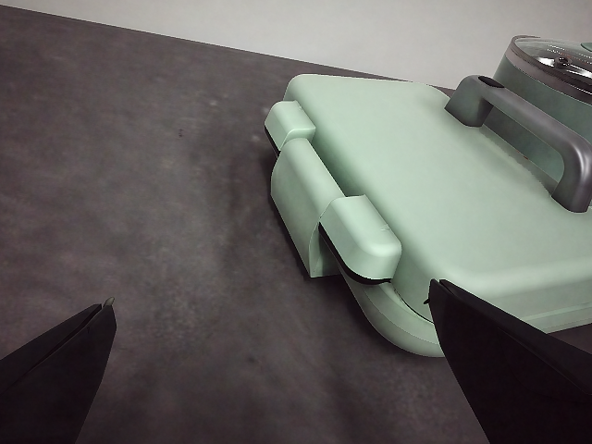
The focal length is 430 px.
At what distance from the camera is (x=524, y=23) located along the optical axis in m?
0.675

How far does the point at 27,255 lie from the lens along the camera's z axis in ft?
0.889

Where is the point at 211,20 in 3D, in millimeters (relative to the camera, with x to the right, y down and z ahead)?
(-122, -291, 621)

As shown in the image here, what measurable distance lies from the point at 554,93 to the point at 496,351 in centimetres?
31.6

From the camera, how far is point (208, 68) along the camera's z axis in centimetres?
56.0

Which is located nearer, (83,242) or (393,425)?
(393,425)

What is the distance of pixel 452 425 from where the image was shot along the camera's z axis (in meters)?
0.246

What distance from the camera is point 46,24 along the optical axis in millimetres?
553

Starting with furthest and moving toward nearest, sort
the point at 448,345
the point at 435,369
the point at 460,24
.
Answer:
the point at 460,24
the point at 435,369
the point at 448,345

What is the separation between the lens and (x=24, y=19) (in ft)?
1.800

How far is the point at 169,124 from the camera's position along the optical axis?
0.432 meters

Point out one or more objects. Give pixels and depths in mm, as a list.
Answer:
- clear lid (534,51): 363 mm

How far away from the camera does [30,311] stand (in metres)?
0.242

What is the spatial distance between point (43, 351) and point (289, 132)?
0.797 ft

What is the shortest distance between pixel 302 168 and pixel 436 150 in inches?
3.93

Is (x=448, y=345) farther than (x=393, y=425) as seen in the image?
No

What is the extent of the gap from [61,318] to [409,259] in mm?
196

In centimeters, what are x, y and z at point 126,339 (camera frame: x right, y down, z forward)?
(-9.6, 6.6, 24.2)
